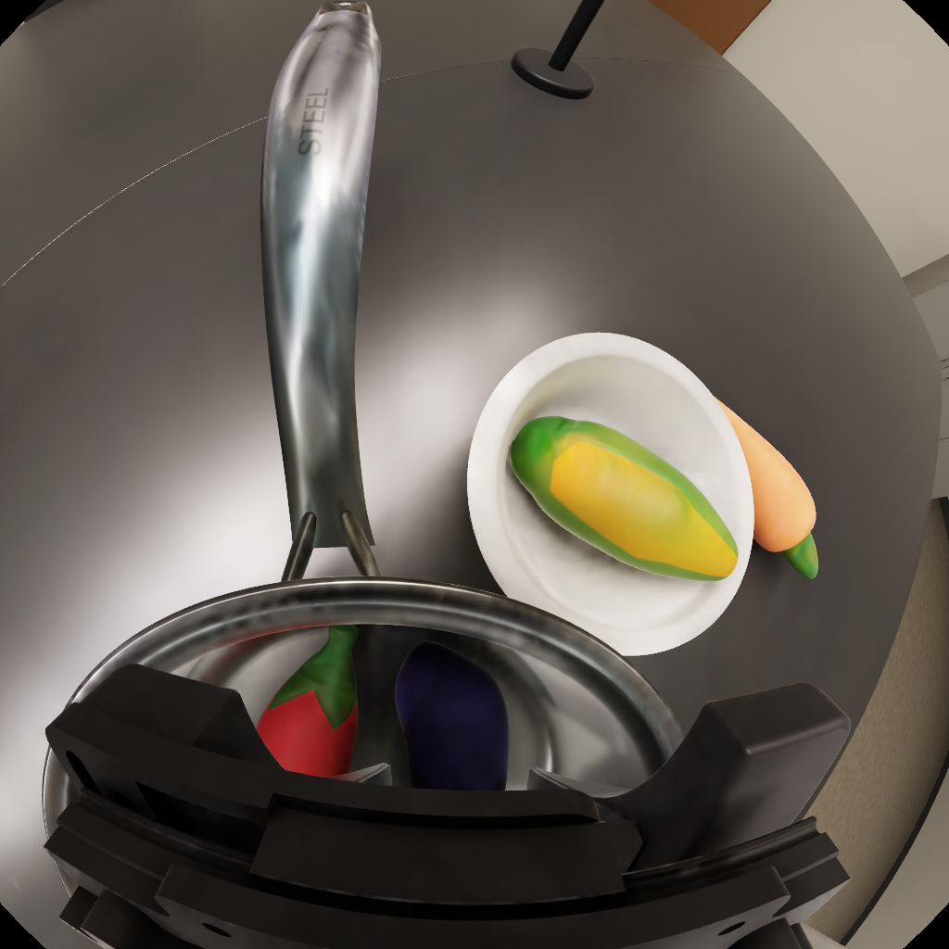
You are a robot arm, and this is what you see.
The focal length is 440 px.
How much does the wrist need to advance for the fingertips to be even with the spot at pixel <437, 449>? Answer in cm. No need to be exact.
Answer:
7 centimetres
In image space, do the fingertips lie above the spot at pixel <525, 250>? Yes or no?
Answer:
no
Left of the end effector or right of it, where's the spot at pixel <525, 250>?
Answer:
right
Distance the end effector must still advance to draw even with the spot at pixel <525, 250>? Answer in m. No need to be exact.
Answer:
0.12 metres
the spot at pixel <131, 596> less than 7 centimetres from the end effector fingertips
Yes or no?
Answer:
no
